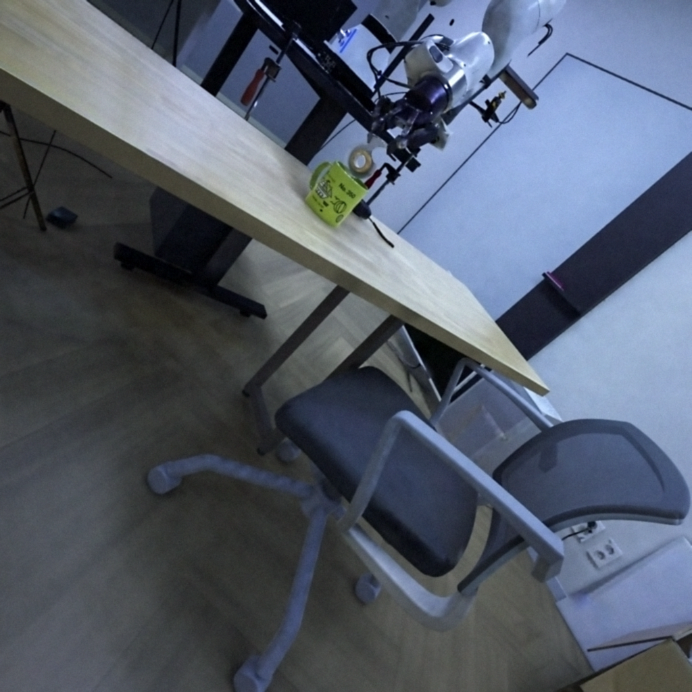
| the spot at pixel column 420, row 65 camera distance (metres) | 0.90 |
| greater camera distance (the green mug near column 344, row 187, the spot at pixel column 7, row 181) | spot at pixel column 7, row 181 |
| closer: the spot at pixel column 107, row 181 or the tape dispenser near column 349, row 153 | tape dispenser near column 349, row 153 |
